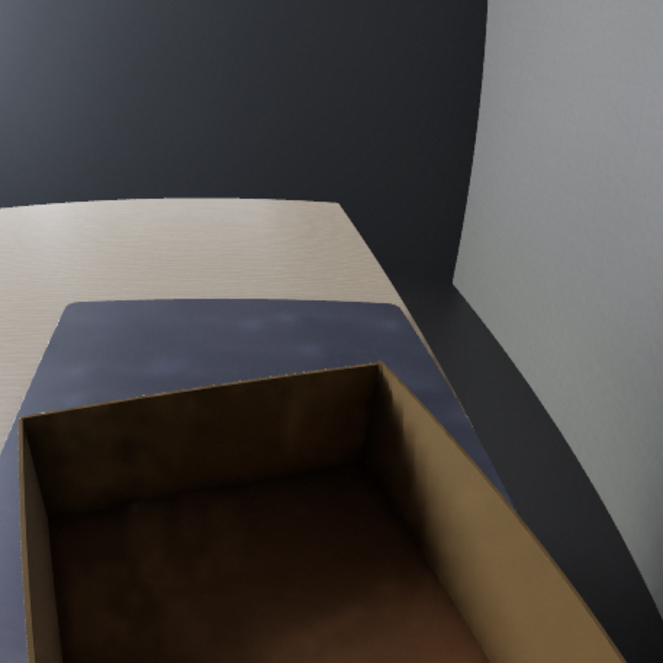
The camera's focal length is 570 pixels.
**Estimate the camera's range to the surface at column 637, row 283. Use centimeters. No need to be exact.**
Roughly 153 cm.

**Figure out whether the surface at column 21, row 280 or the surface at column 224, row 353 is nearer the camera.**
The surface at column 224, row 353.

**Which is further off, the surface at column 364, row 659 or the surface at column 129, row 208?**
The surface at column 129, row 208.

